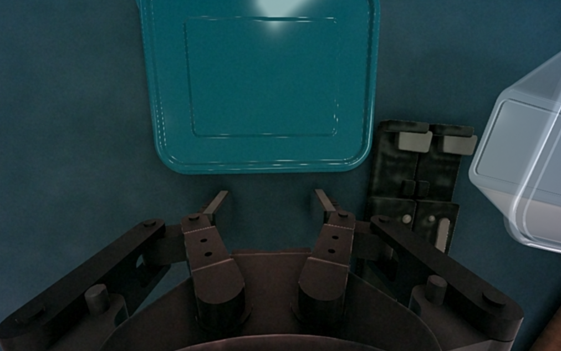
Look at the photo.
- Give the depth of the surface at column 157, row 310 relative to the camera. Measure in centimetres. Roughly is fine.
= 6
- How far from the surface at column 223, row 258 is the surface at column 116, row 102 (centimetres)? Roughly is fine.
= 13
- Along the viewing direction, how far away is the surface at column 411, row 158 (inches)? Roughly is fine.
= 6
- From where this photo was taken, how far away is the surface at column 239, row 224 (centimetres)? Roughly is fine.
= 16
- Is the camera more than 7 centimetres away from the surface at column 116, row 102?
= yes
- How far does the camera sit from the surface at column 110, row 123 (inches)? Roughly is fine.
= 6
